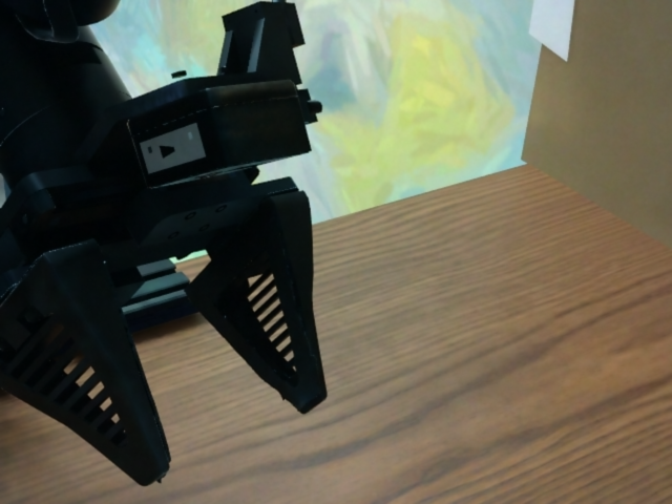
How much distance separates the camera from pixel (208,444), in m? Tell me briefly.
Somewhere near 0.597 metres.

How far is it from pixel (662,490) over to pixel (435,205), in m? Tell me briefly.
Straight line: 0.325 metres.

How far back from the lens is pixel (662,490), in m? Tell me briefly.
0.587 metres from the camera.

